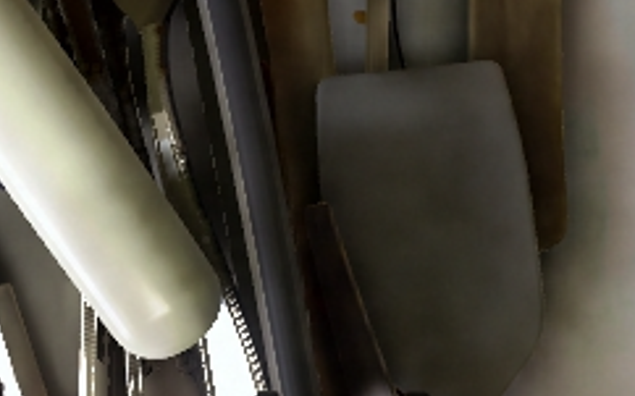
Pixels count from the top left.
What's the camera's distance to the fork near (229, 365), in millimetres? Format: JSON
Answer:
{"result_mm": 195}
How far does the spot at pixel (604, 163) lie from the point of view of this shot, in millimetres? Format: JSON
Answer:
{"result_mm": 207}
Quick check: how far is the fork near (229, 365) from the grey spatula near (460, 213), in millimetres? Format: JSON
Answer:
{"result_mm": 71}
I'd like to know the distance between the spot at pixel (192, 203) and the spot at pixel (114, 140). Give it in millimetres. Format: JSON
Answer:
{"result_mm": 25}
